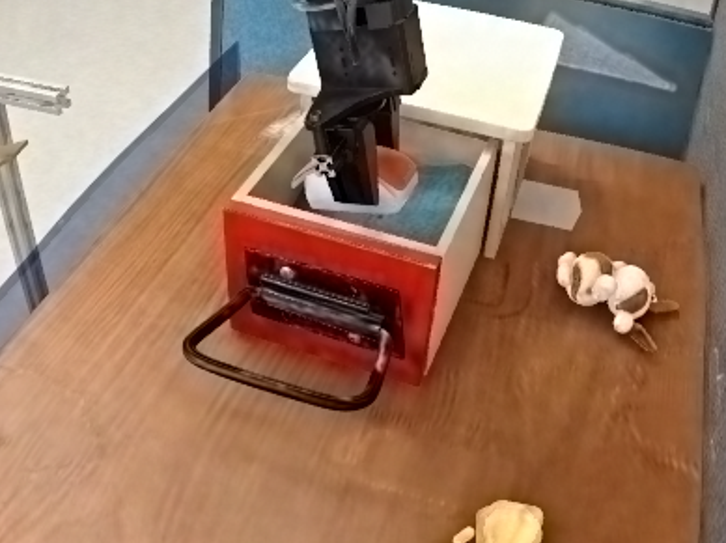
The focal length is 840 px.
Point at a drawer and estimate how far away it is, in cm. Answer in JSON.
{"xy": [299, 252], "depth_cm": 42.0}
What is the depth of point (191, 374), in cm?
44.7
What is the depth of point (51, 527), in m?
0.364
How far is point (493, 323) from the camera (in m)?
0.487
